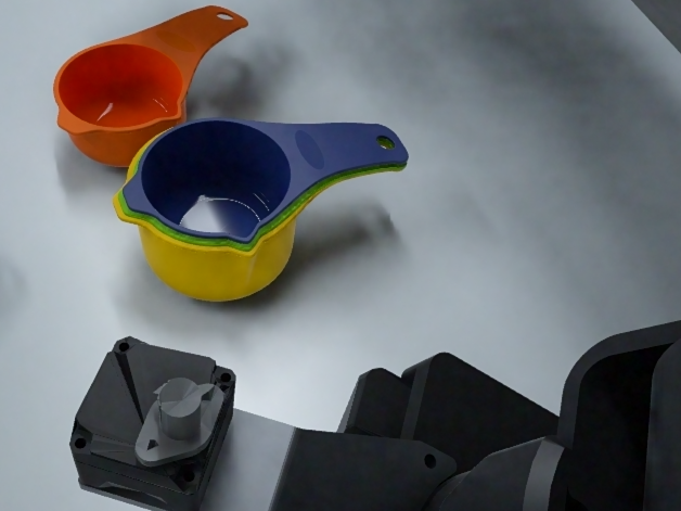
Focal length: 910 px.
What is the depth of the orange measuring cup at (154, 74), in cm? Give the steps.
Real size ≈ 5.9 cm
Opposite edges: (124, 36), (186, 115)
Size in the image = √((186 - 124)² + (115 - 36)²) = 100 px
Depth = focal length · real size / size in the image = 910 · 5.9 / 100 = 53.7 cm
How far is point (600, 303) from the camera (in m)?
0.479
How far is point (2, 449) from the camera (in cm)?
40.6
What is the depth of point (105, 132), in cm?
47.5
